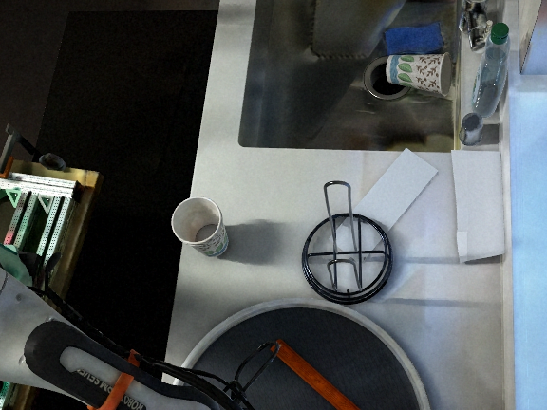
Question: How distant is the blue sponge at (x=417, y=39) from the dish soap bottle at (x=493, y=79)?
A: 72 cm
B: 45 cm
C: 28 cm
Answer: B

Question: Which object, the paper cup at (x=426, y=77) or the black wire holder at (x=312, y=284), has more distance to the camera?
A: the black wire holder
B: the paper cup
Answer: B

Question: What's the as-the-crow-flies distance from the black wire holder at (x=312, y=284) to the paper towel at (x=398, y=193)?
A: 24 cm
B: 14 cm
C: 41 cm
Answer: A

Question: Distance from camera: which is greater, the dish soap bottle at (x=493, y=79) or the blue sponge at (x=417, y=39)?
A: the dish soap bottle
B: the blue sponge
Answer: B

